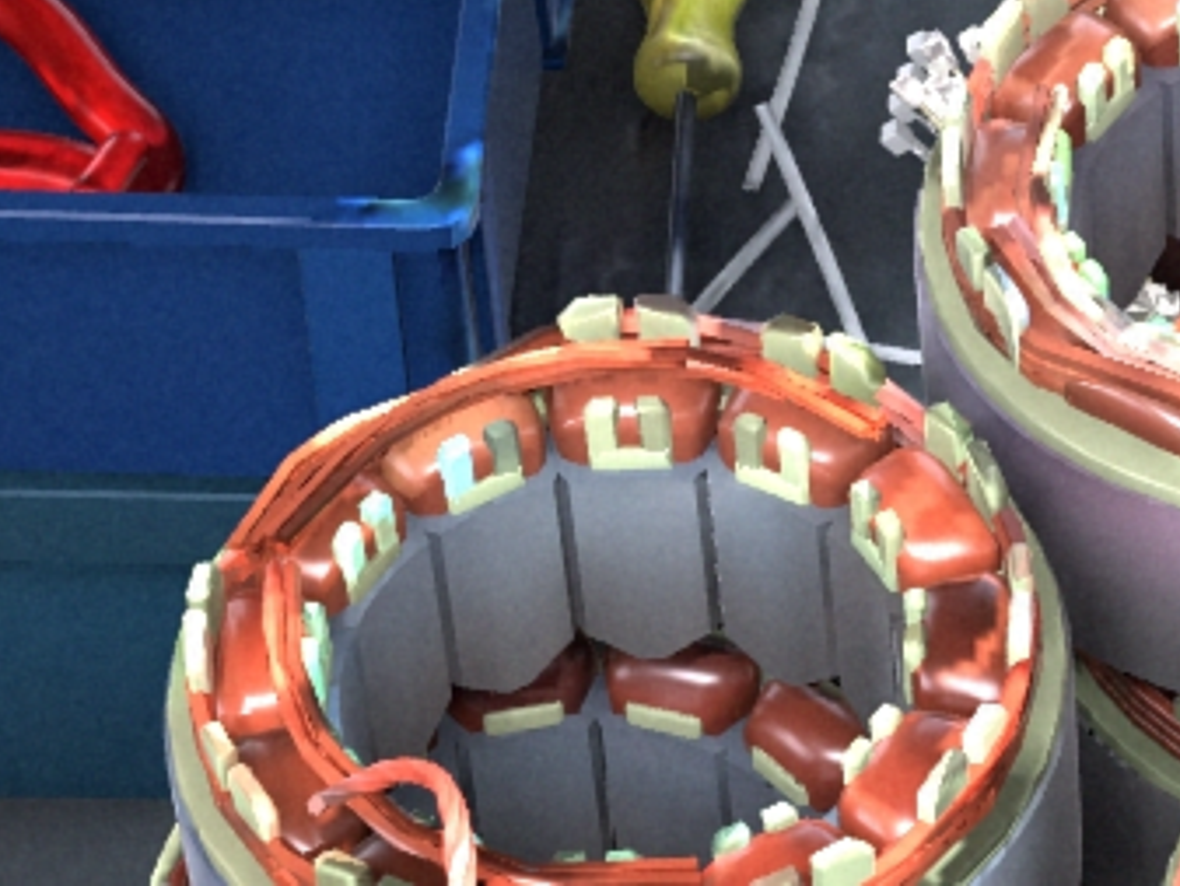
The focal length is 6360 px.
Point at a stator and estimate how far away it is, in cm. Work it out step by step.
Location: (285, 737)
Endpoints: (189, 590), (1060, 590)
Size in pixels = 1060 - 189 = 871 px
Real size ≈ 11.5 cm
Depth = focal length · real size / size in pixels = 6360 · 11.5 / 871 = 84.0 cm
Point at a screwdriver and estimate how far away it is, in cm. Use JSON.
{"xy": [688, 78], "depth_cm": 130.4}
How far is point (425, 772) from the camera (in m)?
0.782
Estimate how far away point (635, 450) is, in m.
0.867
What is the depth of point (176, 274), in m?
1.088
